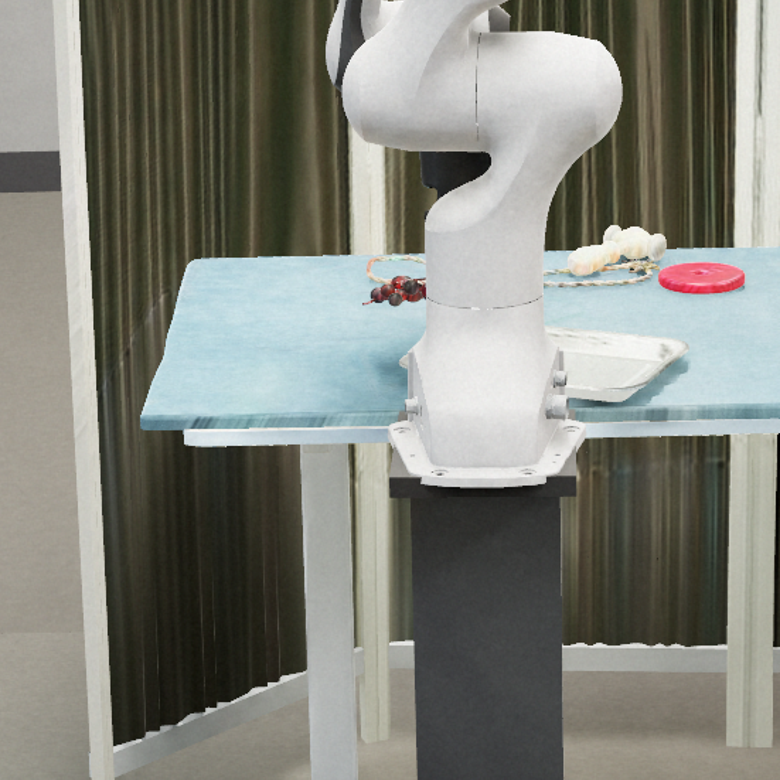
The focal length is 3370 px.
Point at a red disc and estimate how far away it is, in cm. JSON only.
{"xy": [721, 273], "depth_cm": 373.7}
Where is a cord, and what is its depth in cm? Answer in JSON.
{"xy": [630, 264], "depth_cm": 381.2}
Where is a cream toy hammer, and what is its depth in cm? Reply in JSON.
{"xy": [632, 248], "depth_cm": 383.9}
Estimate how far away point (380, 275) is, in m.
3.826
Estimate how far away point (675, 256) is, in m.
3.865
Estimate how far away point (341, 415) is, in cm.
332.8
